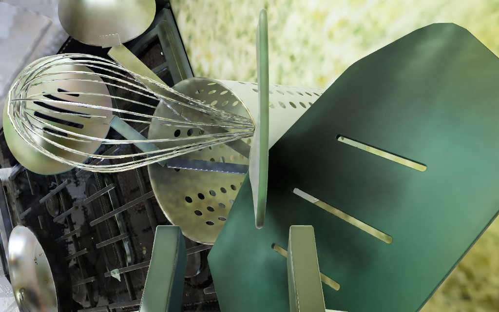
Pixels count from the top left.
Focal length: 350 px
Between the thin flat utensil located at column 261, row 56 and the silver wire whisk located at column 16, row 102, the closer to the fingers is the thin flat utensil.
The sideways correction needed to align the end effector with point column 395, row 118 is seven centimetres to the right.
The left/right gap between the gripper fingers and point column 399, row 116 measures eight centimetres to the right.
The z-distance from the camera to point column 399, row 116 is seventeen centimetres.
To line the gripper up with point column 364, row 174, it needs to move six centimetres to the right.
